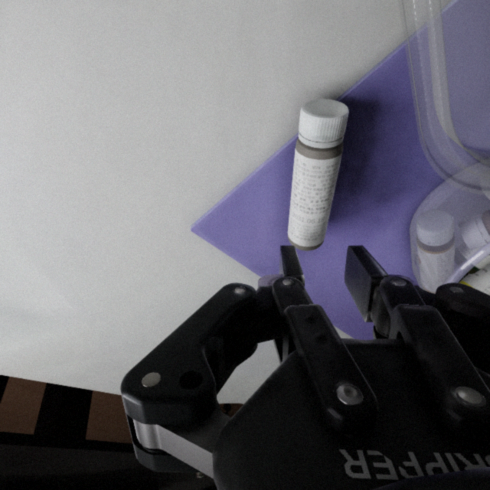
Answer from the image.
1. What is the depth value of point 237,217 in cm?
18.7
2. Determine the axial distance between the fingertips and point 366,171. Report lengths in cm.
3.1
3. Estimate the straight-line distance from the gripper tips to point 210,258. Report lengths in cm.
7.6
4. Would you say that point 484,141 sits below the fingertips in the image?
no
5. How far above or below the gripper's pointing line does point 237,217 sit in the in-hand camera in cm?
up by 1.7
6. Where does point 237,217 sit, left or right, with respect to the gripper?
left
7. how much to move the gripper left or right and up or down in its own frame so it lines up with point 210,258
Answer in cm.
left by 6.4 and down by 1.6
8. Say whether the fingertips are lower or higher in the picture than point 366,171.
lower
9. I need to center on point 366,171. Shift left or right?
right
